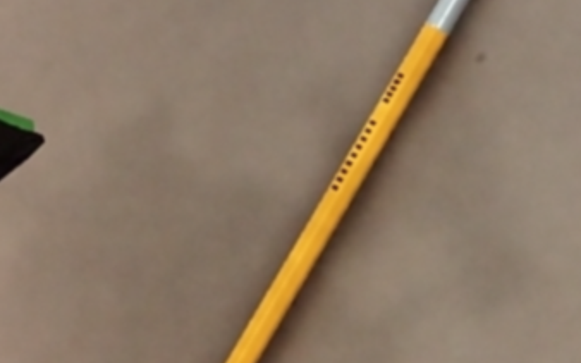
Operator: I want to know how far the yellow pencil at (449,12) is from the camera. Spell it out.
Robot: Three hundred thirty-nine millimetres.
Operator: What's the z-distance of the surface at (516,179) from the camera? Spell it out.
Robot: Three hundred fourteen millimetres.
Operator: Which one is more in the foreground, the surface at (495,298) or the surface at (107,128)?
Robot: The surface at (495,298).
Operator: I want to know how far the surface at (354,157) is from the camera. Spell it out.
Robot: Three hundred thirty-eight millimetres.
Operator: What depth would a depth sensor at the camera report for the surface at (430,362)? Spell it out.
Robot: Three hundred nine millimetres.
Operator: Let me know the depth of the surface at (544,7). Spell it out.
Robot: Three hundred twenty-nine millimetres.
